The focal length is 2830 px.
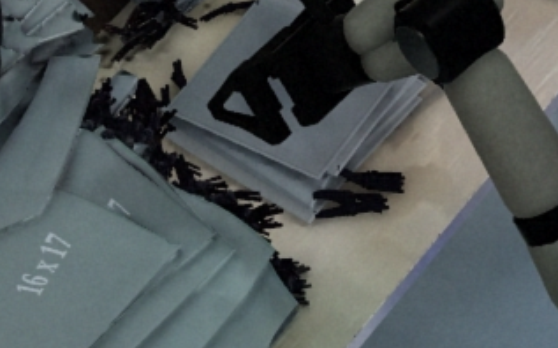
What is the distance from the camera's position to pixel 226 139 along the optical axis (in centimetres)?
250.6

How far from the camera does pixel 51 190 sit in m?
2.321

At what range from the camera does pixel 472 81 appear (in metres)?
2.043

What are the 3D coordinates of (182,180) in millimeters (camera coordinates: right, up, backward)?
(-82, -5, -2408)

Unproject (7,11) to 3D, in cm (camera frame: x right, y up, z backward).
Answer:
(-23.1, 13.9, -240.4)

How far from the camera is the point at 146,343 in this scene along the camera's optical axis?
2.289 metres

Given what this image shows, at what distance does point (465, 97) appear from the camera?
2.048m

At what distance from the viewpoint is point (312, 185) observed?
8.113 feet

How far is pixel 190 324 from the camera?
2.305 meters

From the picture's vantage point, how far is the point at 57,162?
2.339 meters

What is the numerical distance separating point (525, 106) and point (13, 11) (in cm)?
56.2

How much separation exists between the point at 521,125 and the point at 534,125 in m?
0.010

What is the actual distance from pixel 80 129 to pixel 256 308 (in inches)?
8.37

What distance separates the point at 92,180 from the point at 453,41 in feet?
1.440

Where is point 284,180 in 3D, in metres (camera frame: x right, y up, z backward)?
(0.005, -0.005, -2.477)

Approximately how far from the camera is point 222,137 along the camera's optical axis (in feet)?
8.228
